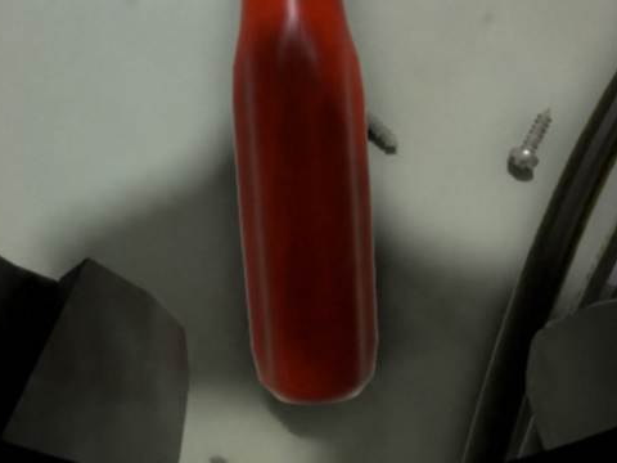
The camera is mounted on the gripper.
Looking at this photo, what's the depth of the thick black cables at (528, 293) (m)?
0.170 metres or so.

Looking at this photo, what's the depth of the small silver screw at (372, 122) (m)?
0.171 metres or so.

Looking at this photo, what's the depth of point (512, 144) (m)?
0.177 metres or so.

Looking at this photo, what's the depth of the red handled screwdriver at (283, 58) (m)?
0.150 metres or so.

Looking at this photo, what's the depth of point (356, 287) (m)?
0.155 metres or so.

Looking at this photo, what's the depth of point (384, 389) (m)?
0.178 metres or so.

